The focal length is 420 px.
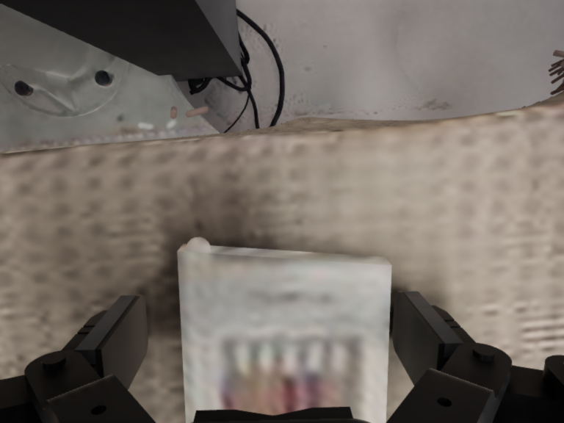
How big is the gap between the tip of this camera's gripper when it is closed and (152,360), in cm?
4.7

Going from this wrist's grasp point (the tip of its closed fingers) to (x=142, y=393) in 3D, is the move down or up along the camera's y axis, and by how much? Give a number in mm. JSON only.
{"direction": "down", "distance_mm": 31}

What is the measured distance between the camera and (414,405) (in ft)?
0.24

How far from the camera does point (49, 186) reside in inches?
5.45

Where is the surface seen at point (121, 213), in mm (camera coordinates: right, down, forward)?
(-54, 1, 140)

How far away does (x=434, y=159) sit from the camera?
139mm

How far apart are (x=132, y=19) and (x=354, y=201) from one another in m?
0.34

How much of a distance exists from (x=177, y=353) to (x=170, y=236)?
4.3 centimetres

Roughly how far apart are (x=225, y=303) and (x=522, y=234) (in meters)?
0.10

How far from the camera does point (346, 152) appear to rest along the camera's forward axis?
139 mm

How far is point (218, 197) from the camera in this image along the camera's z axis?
14.0 centimetres

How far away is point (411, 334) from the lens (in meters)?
0.13

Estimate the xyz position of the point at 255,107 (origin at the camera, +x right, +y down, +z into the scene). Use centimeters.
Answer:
(-5.2, -20.6, 82.3)

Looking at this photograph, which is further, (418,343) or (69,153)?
(69,153)

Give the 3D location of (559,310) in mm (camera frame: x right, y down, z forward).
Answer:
(99, 35, 149)

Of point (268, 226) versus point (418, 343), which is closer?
point (418, 343)

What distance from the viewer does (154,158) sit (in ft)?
0.46

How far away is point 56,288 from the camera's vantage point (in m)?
0.14

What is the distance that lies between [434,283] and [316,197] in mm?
52

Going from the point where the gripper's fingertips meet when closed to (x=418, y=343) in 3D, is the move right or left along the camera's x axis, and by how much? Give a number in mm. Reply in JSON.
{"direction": "right", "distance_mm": 44}

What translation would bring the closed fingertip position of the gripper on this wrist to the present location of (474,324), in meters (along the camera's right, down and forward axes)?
(0.073, 0.005, 0.000)

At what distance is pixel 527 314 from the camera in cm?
14.9

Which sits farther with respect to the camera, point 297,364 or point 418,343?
point 297,364

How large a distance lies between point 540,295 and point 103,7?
36.5cm

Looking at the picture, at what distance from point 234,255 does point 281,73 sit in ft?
2.41
